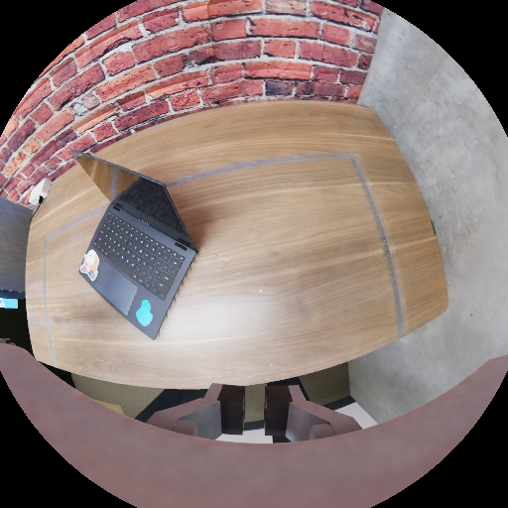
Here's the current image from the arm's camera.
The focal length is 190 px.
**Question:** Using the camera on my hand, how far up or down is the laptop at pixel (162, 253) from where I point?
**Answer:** Up by 12.5 centimeters

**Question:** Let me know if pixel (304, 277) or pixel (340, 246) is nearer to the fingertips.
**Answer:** Pixel (304, 277)

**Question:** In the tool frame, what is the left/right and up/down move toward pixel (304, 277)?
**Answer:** Right by 9.2 centimeters / up by 7.8 centimeters

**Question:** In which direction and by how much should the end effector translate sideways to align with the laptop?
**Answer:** Left by 19.8 centimeters

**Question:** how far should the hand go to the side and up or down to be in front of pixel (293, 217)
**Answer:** Right by 7.5 centimeters / up by 20.2 centimeters

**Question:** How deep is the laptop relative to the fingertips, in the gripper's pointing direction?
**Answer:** 27.7 centimeters

